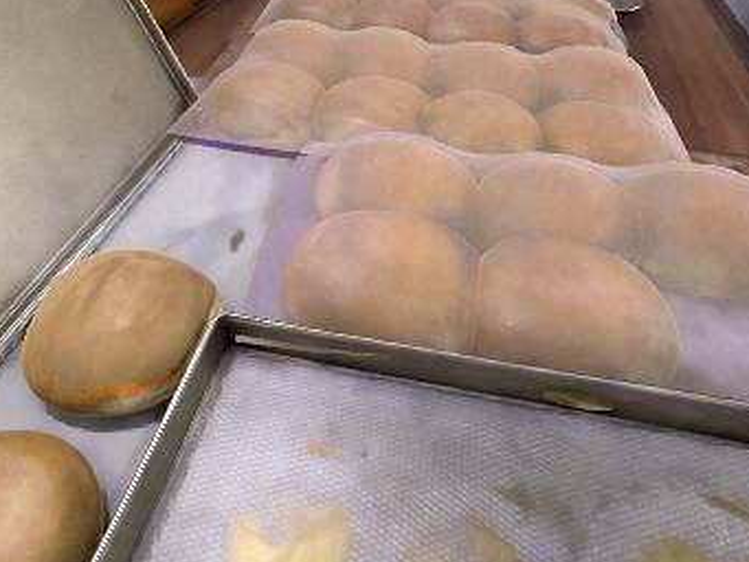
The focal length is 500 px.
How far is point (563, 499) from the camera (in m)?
0.272
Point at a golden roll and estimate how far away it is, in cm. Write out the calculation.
Location: (102, 347)
Endpoints: (69, 414), (161, 252)
Span in the image = sqrt((161 - 69)^2 + (414 - 252)^2) = 186 px
Physical span: about 11.1 cm
Depth = focal length * physical span / span in the image = 500 * 11.1 / 186 = 29.8 cm
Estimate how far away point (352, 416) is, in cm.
30.3
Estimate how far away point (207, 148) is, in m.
0.496
